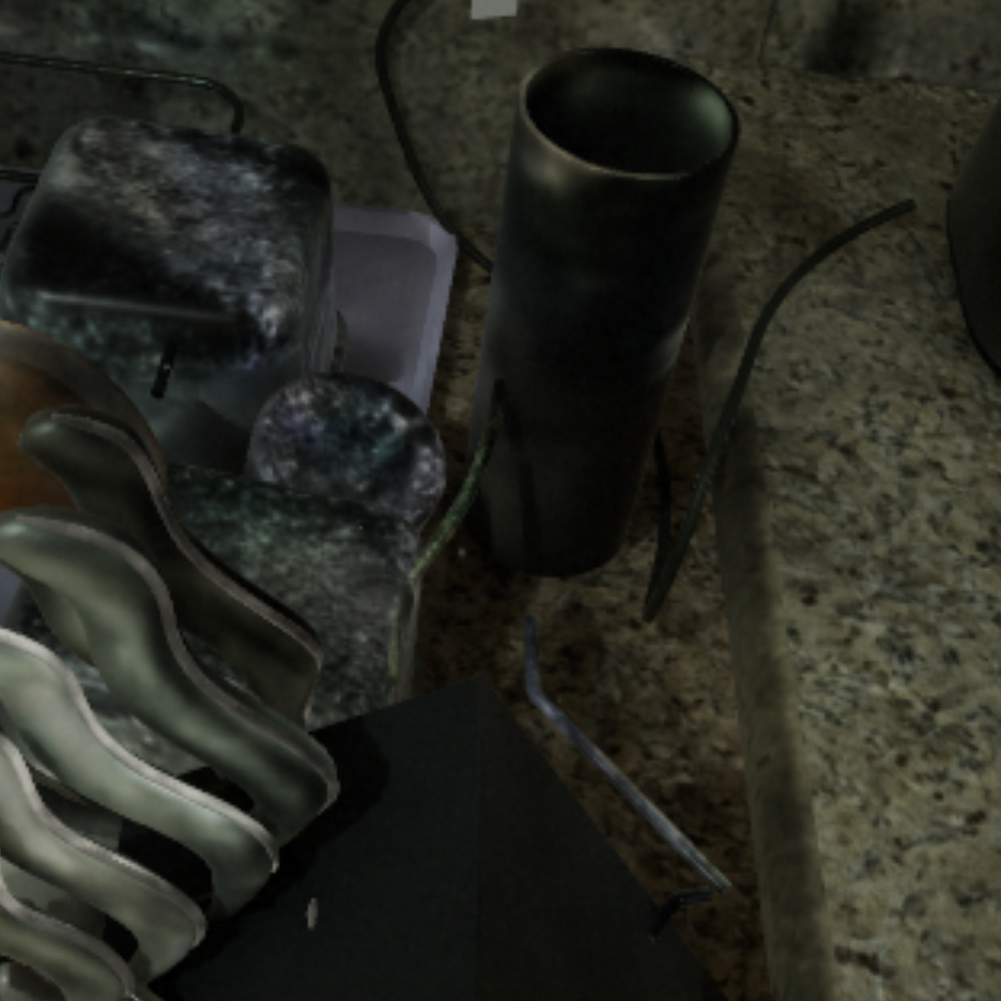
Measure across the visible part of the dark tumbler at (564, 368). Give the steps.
Real span ≈ 22.5 cm
Edges: (514, 570), (643, 51)
Span in pixels = √((643 − 514)² + (570 − 51)²) = 535 px
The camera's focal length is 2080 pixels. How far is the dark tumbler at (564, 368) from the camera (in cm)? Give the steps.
Depth = focal length × real span ÷ span in pixels = 2080 × 22.5 ÷ 535 = 87.5 cm
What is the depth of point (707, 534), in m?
0.93
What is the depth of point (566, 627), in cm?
88.4
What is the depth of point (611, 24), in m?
0.98
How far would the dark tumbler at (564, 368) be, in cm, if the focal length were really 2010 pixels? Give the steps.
Depth = focal length × real span ÷ span in pixels = 2010 × 22.5 ÷ 535 = 84.5 cm
